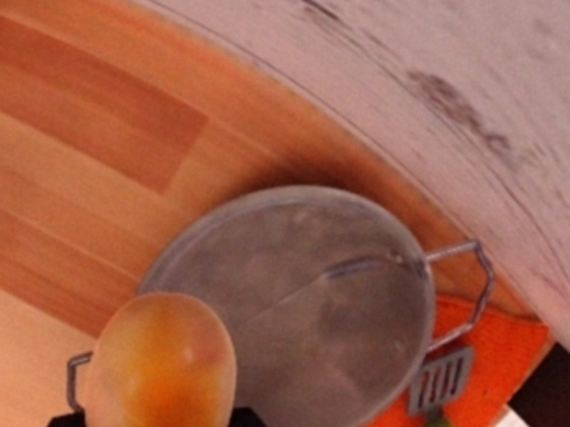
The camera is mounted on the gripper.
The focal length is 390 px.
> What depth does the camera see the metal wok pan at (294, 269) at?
roughly 0.135 m
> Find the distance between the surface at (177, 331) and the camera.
roughly 0.065 m
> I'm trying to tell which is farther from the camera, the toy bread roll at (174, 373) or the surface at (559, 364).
the surface at (559, 364)
